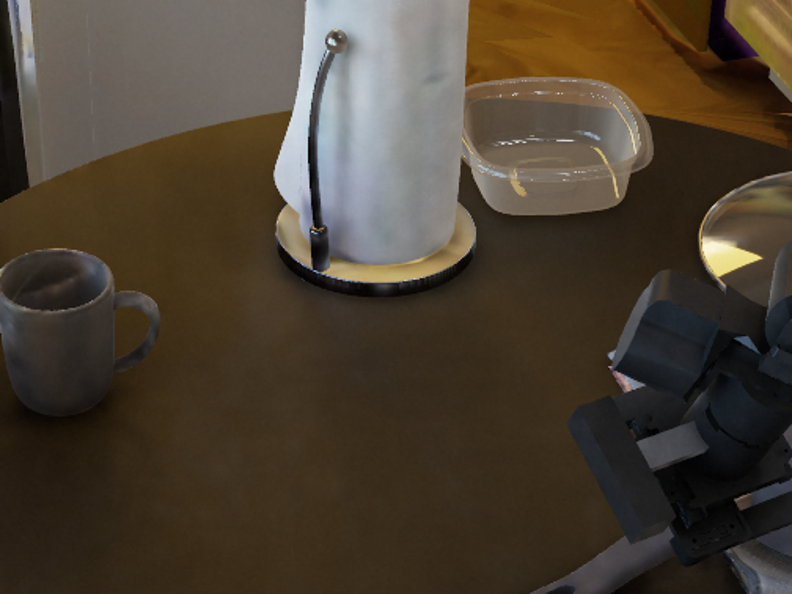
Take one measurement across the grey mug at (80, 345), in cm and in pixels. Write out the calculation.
Physical size ≈ 12.4 cm
Opposite edges: (80, 251), (80, 413)
Size in the image = 413 - 251 = 162 px
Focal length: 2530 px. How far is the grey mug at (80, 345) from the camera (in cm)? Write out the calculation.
Depth = focal length · physical size / size in the image = 2530 · 12.4 / 162 = 193.7 cm
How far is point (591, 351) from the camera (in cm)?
204.3
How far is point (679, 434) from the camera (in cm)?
161.5
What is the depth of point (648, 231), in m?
2.19
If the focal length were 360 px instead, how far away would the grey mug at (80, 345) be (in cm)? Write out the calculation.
Depth = focal length · physical size / size in the image = 360 · 12.4 / 162 = 27.6 cm
